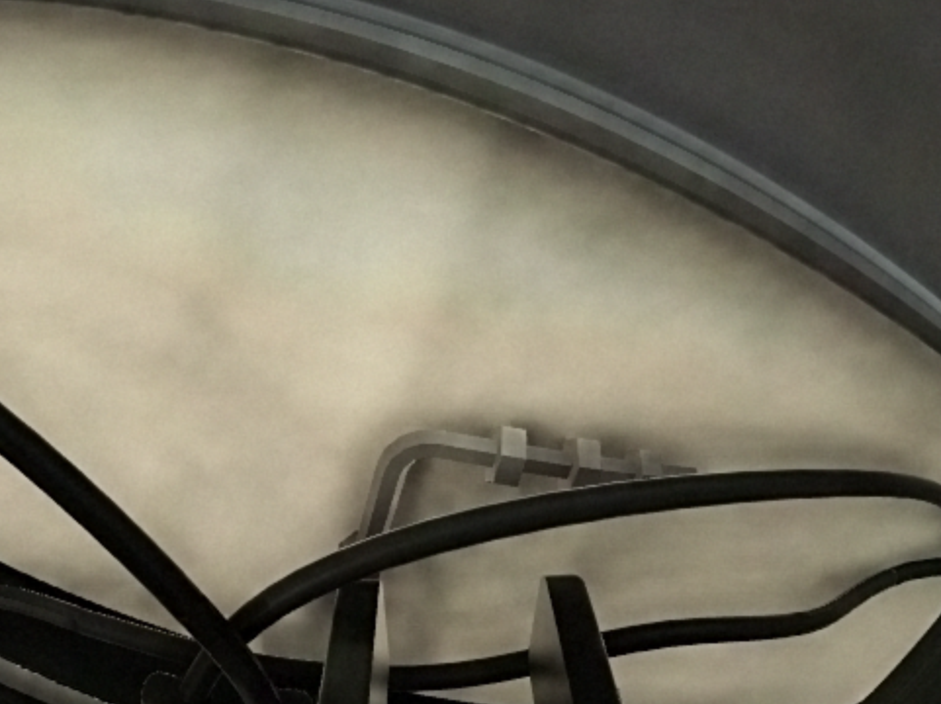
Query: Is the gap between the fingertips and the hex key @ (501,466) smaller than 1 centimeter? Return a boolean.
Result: false
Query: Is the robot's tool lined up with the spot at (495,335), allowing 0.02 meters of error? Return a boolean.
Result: false
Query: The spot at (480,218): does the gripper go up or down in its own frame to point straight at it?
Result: up
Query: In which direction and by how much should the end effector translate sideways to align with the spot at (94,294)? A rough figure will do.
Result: left by 6 centimeters
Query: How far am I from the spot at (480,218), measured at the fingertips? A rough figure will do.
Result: 6 centimeters
